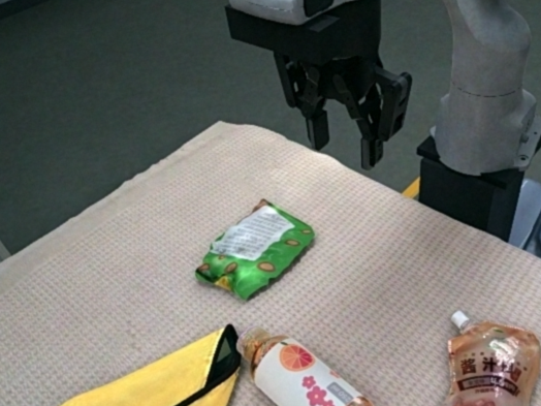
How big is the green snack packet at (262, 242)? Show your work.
Real size: about 15.5 cm
Edge pixels: (215, 283), (293, 217)
Apparent size = sqrt((293 - 215)^2 + (283 - 217)^2) = 102 px
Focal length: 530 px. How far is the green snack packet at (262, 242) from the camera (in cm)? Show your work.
Distance from the camera = focal length * real size / apparent size = 530 * 15.5 / 102 = 80.5 cm
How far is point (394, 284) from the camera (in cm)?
73.4
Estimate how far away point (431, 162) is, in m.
0.922
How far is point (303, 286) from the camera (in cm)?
74.0
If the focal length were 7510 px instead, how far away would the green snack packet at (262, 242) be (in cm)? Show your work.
Distance from the camera = focal length * real size / apparent size = 7510 * 15.5 / 102 = 1141.2 cm
